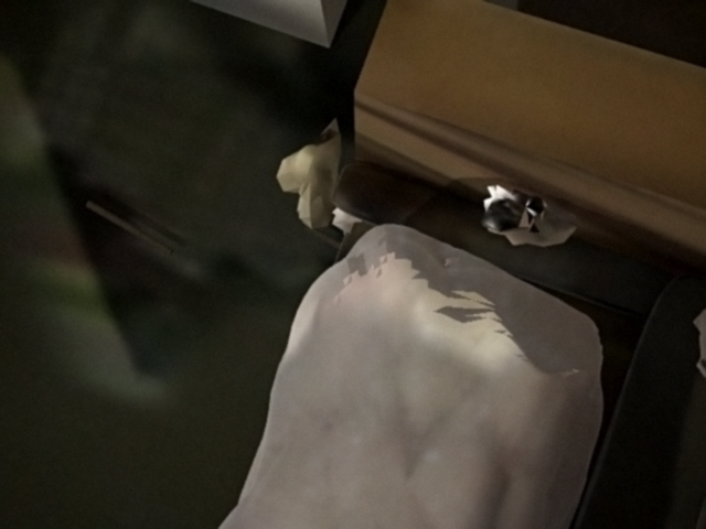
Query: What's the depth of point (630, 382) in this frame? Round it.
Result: 2.1 m
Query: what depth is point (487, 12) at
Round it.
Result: 2.0 m
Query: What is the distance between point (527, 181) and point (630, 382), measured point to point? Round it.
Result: 0.2 m
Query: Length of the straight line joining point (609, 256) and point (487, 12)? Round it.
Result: 0.3 m
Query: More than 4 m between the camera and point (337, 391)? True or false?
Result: false
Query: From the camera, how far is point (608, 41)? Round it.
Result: 2.0 m
